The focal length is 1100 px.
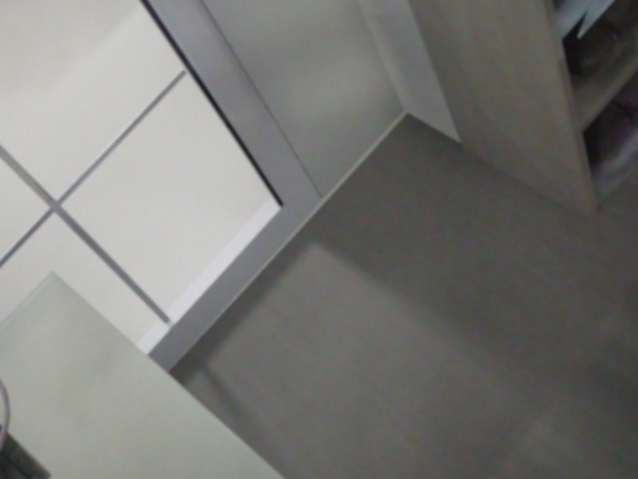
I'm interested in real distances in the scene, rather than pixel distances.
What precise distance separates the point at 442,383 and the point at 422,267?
0.832 ft

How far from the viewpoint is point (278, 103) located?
2118mm

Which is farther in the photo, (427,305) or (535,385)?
(427,305)

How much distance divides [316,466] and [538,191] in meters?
0.698

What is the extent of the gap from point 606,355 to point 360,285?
1.649ft

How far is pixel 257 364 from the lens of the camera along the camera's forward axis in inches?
87.64

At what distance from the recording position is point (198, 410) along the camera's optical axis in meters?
1.352

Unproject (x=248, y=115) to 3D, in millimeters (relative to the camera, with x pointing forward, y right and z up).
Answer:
(2068, -132, 232)

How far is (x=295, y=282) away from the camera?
229.5 cm

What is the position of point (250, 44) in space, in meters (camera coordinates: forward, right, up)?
(1.981, -0.123, 0.350)

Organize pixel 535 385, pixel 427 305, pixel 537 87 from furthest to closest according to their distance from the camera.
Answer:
1. pixel 427 305
2. pixel 535 385
3. pixel 537 87

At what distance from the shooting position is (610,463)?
75.32 inches

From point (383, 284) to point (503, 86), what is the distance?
0.491 meters

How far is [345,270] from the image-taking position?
227.2 centimetres

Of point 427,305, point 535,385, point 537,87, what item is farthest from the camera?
point 427,305

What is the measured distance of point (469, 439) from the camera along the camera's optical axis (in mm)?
2011

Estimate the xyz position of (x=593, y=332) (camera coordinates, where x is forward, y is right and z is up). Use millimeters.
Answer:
(2040, 499, -169)

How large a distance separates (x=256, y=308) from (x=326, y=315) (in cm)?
15.9

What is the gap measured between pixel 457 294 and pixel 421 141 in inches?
15.02

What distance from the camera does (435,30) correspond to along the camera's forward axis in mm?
1968

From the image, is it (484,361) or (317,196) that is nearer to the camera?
(484,361)

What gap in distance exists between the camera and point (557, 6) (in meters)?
1.739
